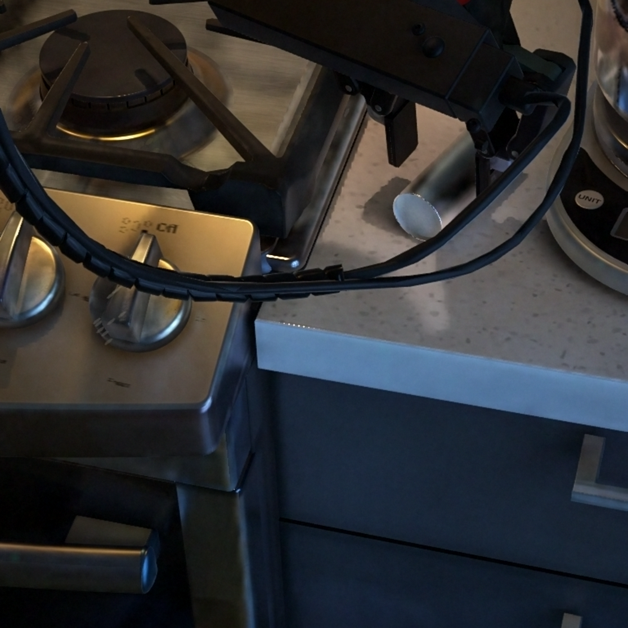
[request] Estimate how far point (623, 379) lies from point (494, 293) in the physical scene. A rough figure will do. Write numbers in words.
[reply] Nine centimetres
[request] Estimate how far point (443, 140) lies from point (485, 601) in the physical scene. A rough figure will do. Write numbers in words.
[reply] Twenty-eight centimetres
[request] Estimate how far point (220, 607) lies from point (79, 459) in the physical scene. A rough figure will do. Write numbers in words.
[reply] Fourteen centimetres
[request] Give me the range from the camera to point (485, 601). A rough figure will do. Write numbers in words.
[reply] One hundred nine centimetres
